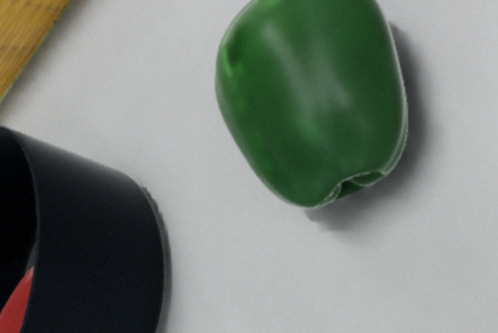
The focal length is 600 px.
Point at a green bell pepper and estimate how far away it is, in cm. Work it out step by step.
Pixel: (296, 121)
Edges: (229, 131), (395, 47)
Size in the image = sqrt((395 - 229)^2 + (131 - 47)^2) = 186 px
Physical size ≈ 7.7 cm
Distance from the camera = focal length * physical size / size in the image = 600 * 7.7 / 186 = 24.8 cm
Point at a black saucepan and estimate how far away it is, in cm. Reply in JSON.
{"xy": [84, 234], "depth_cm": 29.3}
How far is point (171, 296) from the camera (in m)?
0.330
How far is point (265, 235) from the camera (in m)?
0.294
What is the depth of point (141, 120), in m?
0.389
